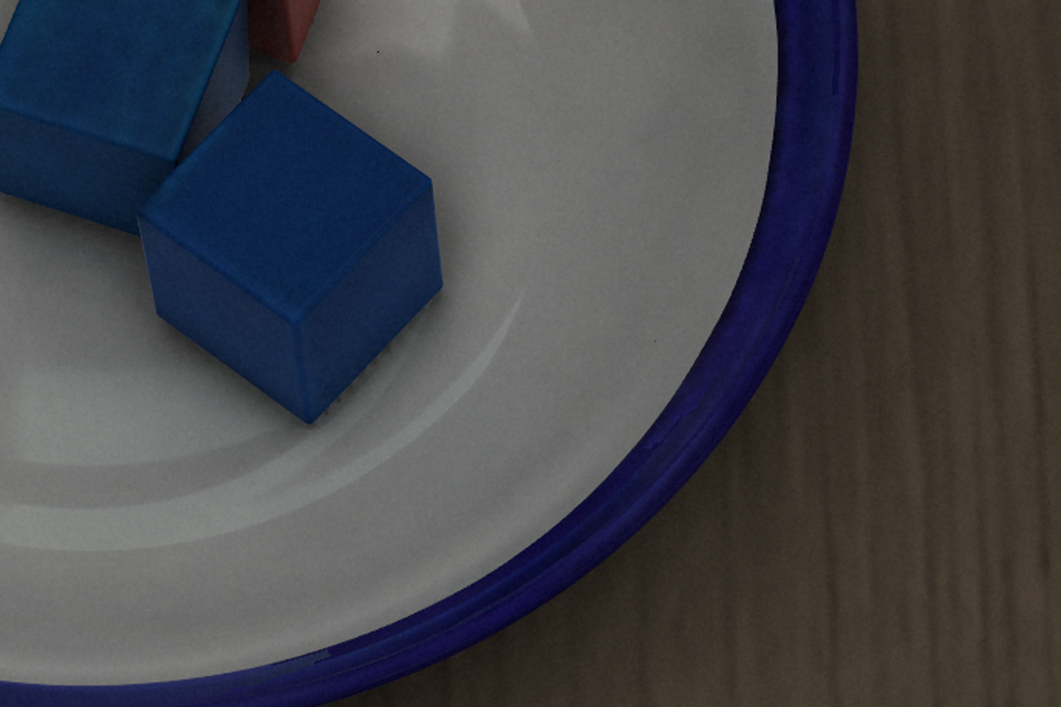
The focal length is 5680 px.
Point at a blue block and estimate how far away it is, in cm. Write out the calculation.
Pixel: (271, 296)
Opposite edges: (193, 150), (392, 340)
Apparent size = √((392 − 193)² + (340 − 150)²) = 275 px
True size ≈ 2.7 cm
Distance from the camera = focal length × true size ÷ apparent size = 5680 × 2.7 ÷ 275 = 55.8 cm
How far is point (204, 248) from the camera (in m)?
0.52
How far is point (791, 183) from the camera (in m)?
0.51
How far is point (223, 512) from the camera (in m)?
0.53
